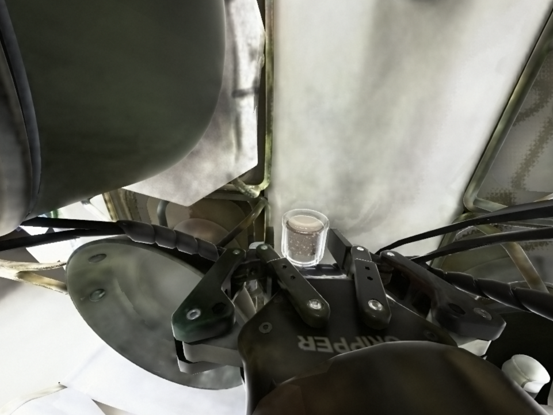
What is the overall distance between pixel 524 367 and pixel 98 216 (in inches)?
16.04

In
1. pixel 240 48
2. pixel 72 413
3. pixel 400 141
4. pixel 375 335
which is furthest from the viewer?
pixel 72 413

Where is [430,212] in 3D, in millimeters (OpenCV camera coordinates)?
(139, 5, 157)

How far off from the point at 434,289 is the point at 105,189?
16.3 centimetres

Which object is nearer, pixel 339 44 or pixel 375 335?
pixel 375 335

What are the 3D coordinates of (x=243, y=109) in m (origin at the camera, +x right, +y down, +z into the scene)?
(-0.020, -0.058, 0.103)

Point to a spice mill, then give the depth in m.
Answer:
(296, 247), 0.149 m

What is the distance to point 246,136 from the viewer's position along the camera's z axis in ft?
0.357

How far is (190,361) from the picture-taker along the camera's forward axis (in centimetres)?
6.9

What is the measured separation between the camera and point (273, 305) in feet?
0.263

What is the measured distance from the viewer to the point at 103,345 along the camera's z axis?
11.60 inches

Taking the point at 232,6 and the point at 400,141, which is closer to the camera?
the point at 232,6

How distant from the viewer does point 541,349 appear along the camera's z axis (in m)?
0.139

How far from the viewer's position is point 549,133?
140 millimetres

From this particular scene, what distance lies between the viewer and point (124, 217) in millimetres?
245

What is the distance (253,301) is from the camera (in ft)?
0.888

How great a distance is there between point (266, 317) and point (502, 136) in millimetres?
198

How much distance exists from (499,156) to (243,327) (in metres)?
0.241
